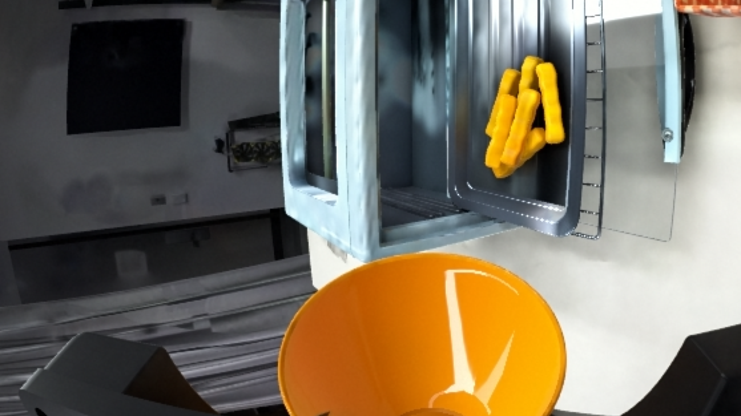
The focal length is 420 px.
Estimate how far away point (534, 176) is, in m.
0.285
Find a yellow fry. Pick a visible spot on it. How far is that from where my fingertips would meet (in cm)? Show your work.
Where the fingertips would meet: pixel (425, 414), depth ≈ 14.3 cm
Yellow fry: pixel (546, 80), depth ≈ 25.3 cm
Ahead = object depth - fingertip depth = 25.3 - 14.3 = 11.0 cm
Right of the fingertips ≈ 7.7 cm
Down from the fingertips ≈ -15.5 cm
Distance = sqrt(ahead^2 + right^2 + down^2) = sqrt(11.0^2 + 7.7^2 + (-15.5)^2) = 20.5 cm
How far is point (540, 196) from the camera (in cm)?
28.2
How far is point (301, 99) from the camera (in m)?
0.395
